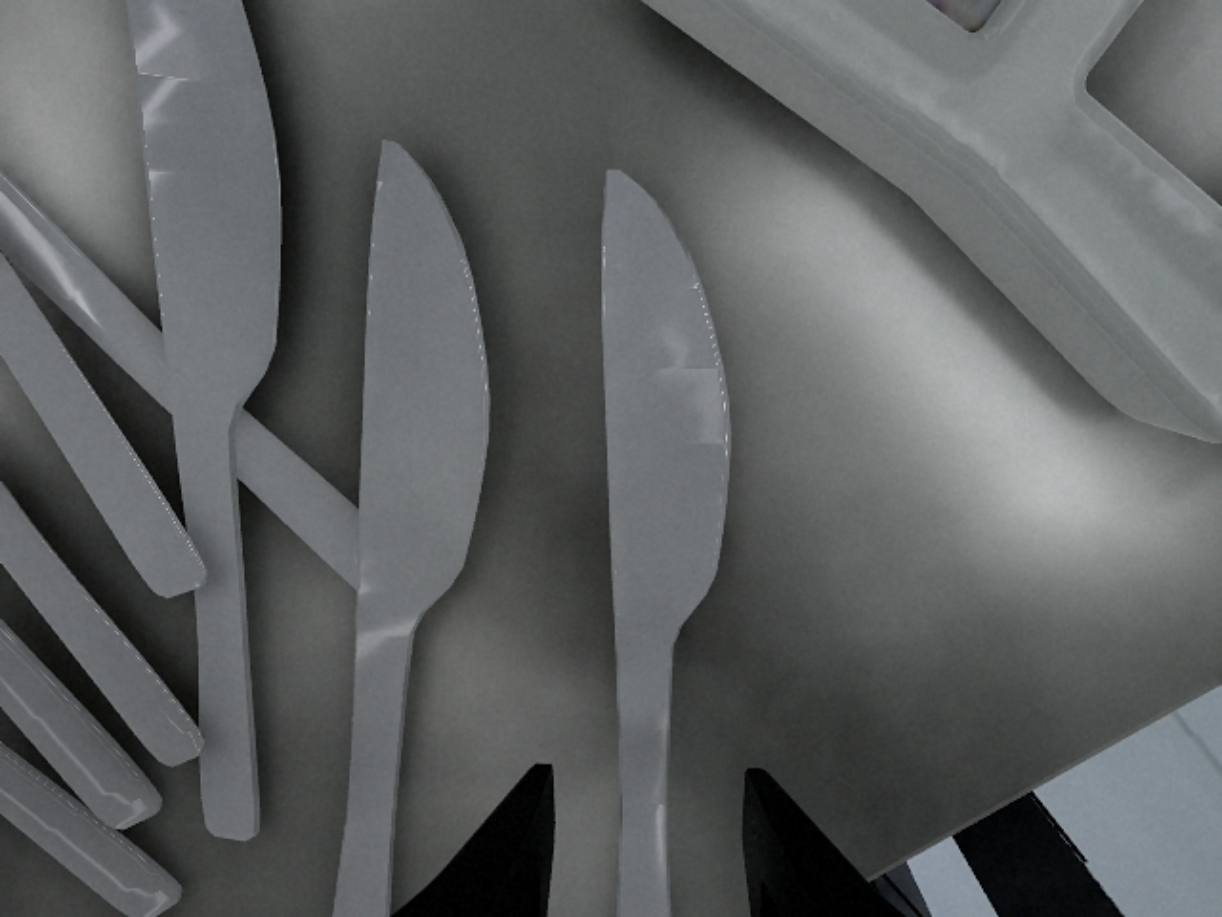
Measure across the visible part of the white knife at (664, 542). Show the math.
True size ≈ 1.8 cm
Opposite edges: (611, 544), (721, 541)
Size in pixels = √((721 - 611)² + (544 - 541)²) = 110 px
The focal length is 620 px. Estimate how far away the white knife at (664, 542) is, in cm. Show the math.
Depth = focal length × true size / size in pixels = 620 × 1.8 / 110 = 10.1 cm
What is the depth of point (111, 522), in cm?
10.0
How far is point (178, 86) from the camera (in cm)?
8.3
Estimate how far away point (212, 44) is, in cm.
8.1
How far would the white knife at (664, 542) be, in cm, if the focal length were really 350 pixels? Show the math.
Depth = focal length × true size / size in pixels = 350 × 1.8 / 110 = 5.7 cm
